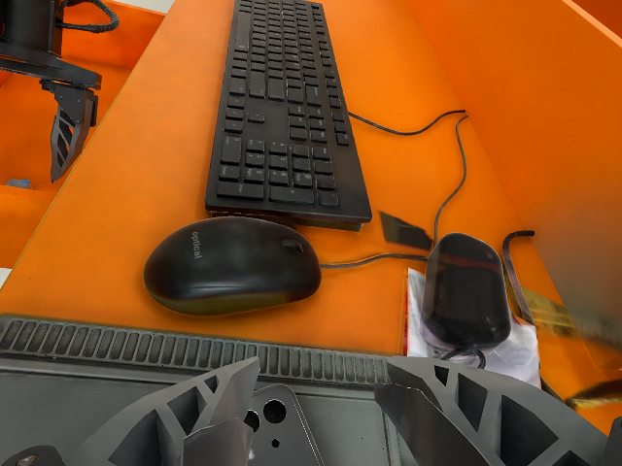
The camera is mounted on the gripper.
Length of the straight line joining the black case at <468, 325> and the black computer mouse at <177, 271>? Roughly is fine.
7 inches.

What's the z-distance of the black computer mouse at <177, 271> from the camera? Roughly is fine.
9 inches.

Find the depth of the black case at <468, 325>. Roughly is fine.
10 inches.

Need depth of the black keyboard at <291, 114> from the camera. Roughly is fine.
15 inches.

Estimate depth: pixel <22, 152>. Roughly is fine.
18 inches.

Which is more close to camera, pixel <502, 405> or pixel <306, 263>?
Pixel <502, 405>.

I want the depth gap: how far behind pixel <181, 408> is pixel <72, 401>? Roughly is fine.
4 inches.

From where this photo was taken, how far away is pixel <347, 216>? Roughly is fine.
12 inches.

